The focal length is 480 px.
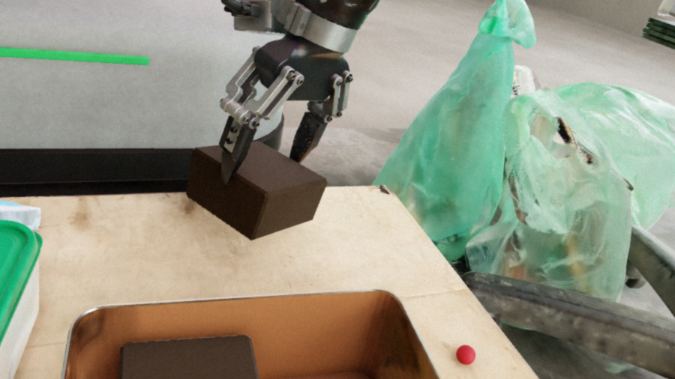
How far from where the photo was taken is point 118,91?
1.872 ft

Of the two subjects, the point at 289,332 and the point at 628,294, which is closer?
the point at 289,332

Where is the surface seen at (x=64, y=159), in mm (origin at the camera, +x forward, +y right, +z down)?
(588, -334, -36)

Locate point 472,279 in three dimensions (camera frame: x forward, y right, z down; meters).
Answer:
(0.535, 0.150, 0.101)

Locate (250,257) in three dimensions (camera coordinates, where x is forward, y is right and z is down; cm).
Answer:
(45.2, -8.2, 6.4)

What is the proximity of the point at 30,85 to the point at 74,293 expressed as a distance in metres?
0.286

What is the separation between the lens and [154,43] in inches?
22.16

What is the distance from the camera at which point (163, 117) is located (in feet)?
1.990

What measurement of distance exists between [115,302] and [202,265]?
3.09 inches

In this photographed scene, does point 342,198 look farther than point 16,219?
Yes

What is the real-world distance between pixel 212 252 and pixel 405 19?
2.018m

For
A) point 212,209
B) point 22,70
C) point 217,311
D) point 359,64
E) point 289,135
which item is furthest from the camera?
point 359,64

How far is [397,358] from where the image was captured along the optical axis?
317 mm

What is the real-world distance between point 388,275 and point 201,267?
0.573 ft

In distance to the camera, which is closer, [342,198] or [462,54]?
[342,198]

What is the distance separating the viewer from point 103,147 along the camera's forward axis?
0.601 meters

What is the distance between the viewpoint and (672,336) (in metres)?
0.460

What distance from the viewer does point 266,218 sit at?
1.276 feet

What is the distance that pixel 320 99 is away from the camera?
40.6 centimetres

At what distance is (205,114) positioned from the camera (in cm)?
62.4

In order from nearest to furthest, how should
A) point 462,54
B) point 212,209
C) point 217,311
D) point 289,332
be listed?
point 217,311, point 289,332, point 212,209, point 462,54

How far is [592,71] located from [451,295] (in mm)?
1904

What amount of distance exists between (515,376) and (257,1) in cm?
36.2
